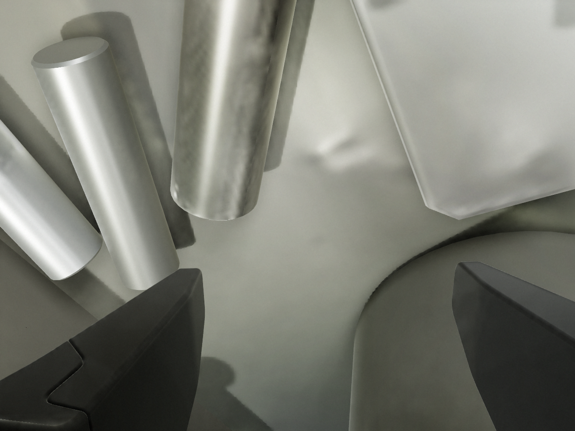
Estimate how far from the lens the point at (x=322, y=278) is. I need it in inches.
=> The point at (x=322, y=278) sits about 10.5 in away.
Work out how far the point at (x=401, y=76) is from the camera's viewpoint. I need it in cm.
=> About 16.9 cm.
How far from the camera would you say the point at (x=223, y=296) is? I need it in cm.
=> The camera is 28.4 cm from the point at (x=223, y=296).
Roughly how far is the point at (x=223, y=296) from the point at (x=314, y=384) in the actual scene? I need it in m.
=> ~0.076 m
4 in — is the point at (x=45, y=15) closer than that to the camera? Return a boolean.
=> False
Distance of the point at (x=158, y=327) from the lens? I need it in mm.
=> Its depth is about 79 mm.
